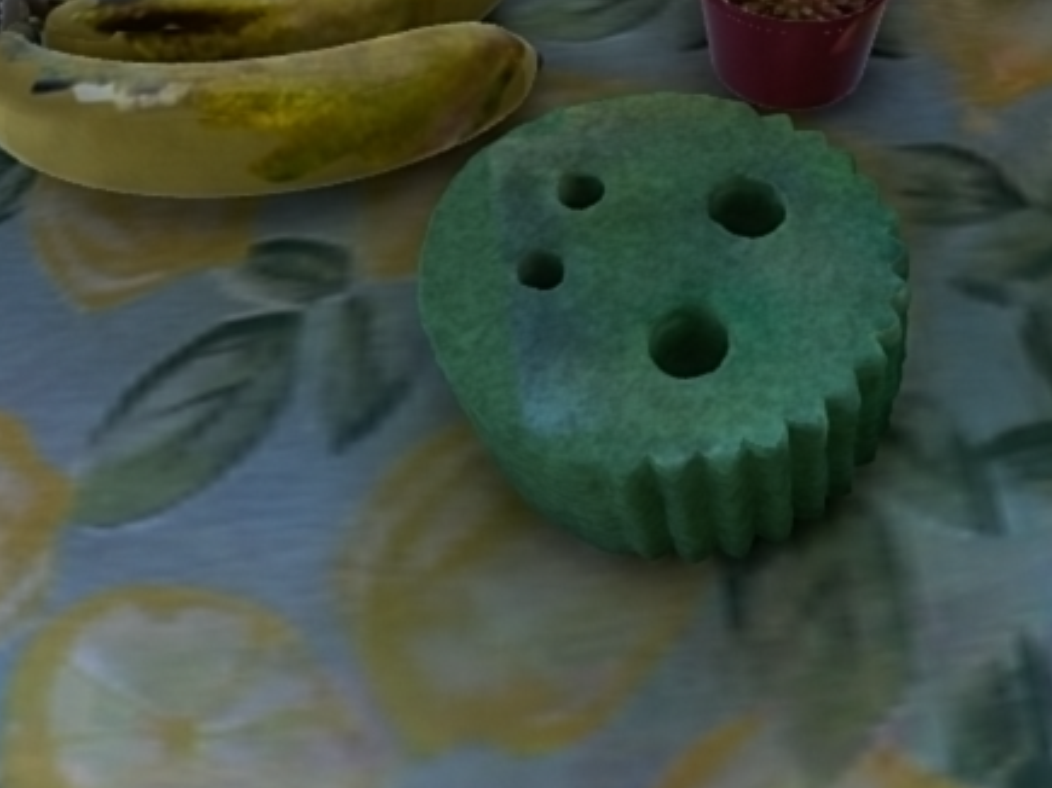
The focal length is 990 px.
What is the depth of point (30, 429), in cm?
22.4
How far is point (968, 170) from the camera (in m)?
0.239
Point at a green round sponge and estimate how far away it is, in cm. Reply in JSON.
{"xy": [637, 385], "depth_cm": 17.0}
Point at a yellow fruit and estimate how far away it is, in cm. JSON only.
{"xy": [305, 56], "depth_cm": 24.6}
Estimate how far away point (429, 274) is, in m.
0.191
